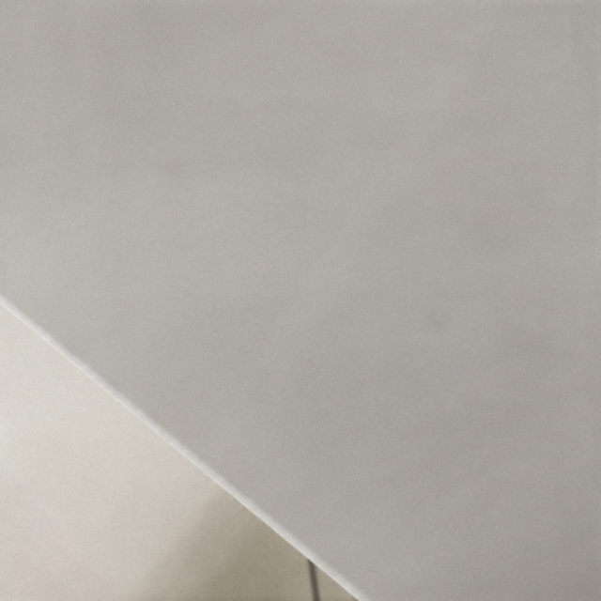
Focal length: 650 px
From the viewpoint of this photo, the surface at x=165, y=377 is 0.081 m away.
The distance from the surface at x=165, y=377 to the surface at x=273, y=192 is 0.029 m.
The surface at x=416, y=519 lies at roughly 0.078 m from the camera.
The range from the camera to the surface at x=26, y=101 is 0.092 m.
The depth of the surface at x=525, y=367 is 0.085 m.
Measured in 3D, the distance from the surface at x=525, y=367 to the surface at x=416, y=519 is 0.024 m.
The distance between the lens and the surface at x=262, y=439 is 0.080 m.
